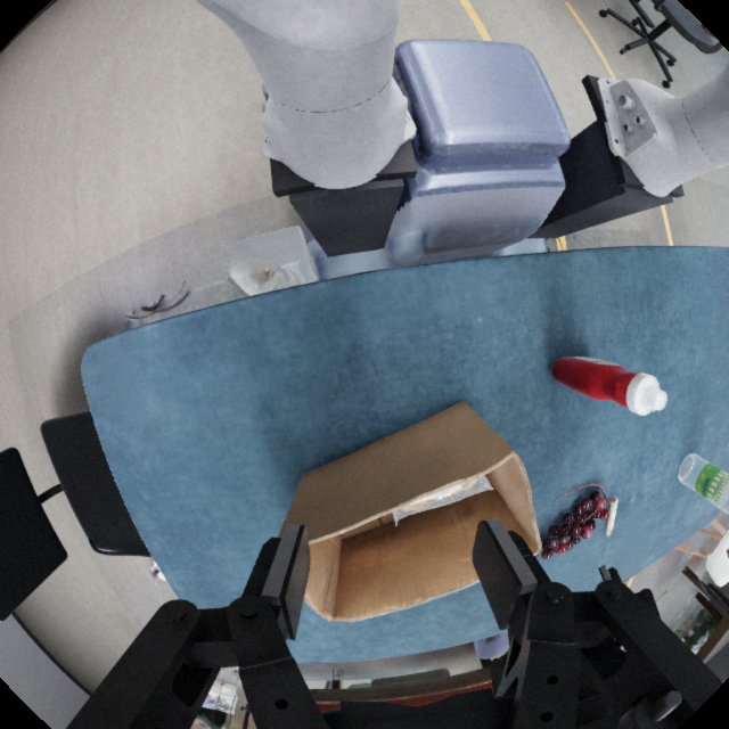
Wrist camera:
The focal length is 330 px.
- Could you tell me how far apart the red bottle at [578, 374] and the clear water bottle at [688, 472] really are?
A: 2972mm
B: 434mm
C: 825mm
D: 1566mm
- B: 434mm
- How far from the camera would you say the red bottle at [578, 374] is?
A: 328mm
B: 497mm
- A: 328mm
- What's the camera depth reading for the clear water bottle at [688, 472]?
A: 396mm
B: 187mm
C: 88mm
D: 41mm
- A: 396mm
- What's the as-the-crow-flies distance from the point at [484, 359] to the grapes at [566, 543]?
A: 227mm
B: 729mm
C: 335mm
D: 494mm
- C: 335mm
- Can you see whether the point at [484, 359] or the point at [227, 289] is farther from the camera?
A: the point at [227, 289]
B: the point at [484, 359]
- A: the point at [227, 289]
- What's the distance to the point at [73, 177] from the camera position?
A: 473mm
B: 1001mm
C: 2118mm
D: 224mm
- B: 1001mm
